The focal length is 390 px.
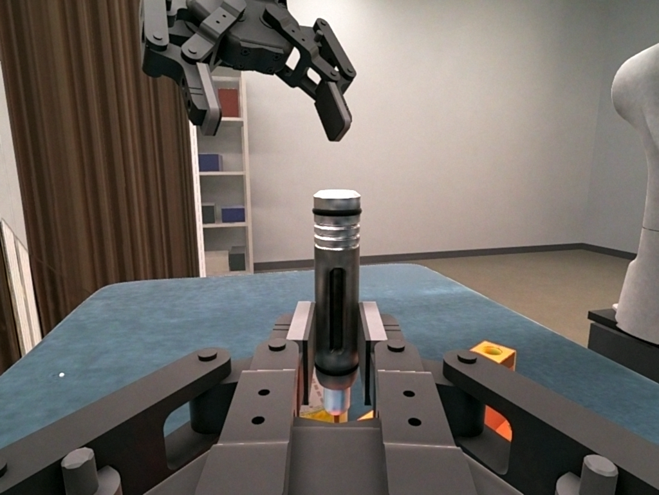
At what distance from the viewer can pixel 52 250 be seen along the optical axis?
3.187ft

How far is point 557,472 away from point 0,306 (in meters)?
1.08

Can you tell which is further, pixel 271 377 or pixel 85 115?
pixel 85 115

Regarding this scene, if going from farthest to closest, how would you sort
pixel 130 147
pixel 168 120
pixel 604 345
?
pixel 168 120
pixel 130 147
pixel 604 345

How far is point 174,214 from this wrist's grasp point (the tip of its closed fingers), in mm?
1193

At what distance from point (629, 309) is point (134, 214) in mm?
1147

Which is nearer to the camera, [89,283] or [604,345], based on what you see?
[604,345]

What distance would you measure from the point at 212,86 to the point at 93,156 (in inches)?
38.45

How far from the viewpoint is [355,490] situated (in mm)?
64

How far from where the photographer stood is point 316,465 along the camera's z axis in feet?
0.23

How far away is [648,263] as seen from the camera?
51.8 centimetres

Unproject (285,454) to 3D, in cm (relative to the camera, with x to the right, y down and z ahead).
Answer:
(-0.7, 3.2, 6.1)

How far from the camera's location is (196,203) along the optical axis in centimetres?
128.1

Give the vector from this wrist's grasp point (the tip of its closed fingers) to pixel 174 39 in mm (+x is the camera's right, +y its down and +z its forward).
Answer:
(-129, -202, 173)

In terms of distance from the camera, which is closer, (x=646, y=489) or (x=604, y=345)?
(x=646, y=489)

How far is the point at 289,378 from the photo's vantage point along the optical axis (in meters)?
0.09

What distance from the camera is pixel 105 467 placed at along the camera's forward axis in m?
0.08

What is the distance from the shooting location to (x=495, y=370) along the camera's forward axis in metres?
0.10

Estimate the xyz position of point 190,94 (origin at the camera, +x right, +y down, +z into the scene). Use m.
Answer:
(-0.078, -0.086, 0.223)

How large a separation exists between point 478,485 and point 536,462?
0.085 feet

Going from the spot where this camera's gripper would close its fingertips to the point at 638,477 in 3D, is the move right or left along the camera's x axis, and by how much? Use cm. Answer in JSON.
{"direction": "right", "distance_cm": 4.9}

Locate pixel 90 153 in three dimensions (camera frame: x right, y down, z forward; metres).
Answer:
(-0.616, -0.241, 1.017)

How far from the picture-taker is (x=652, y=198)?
51.3cm

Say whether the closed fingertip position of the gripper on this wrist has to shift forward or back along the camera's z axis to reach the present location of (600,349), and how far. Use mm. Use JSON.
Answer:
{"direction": "forward", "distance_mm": 426}

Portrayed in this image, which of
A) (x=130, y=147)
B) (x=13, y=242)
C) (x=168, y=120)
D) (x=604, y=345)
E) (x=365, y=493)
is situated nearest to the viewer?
(x=365, y=493)

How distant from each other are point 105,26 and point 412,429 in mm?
1265

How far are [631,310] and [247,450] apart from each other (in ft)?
2.10
